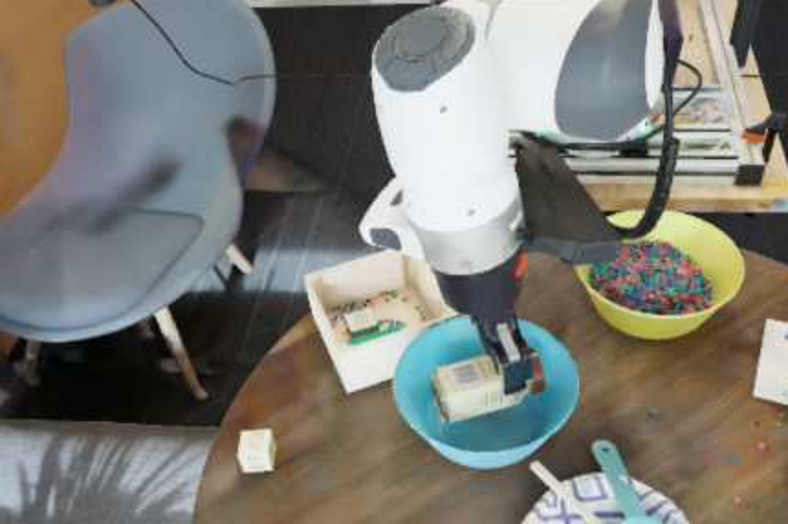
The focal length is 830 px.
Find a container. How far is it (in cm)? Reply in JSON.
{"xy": [464, 391], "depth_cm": 77.5}
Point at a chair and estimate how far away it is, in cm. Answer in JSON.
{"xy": [167, 149], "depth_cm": 225.1}
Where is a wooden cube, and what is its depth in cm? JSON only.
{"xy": [257, 457], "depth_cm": 80.3}
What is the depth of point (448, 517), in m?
0.771
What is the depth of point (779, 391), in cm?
84.0
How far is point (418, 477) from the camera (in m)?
0.804
